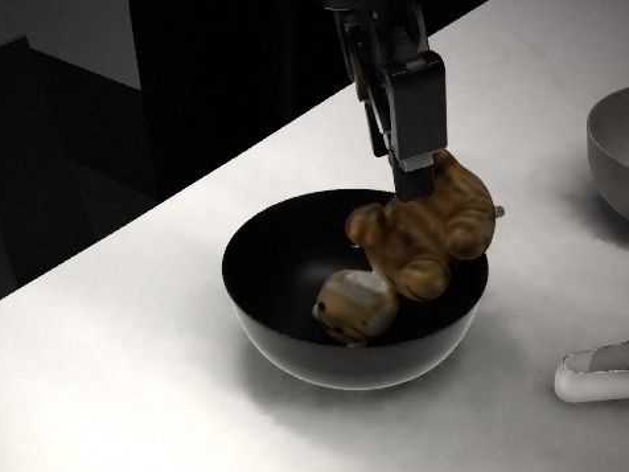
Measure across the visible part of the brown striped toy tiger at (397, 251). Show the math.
Actual span ≈ 13.9 cm
Edge pixels: (312, 314), (486, 187)
Span in the image = √((486 − 312)² + (314 − 187)²) = 215 px
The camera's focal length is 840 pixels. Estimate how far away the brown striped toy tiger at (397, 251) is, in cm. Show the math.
Depth = focal length × actual span / span in the image = 840 × 13.9 / 215 = 54.3 cm
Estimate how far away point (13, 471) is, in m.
0.523
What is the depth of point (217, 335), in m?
0.601
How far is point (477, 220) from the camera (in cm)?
48.5
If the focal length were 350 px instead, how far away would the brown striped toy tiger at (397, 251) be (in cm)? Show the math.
Depth = focal length × actual span / span in the image = 350 × 13.9 / 215 = 22.6 cm
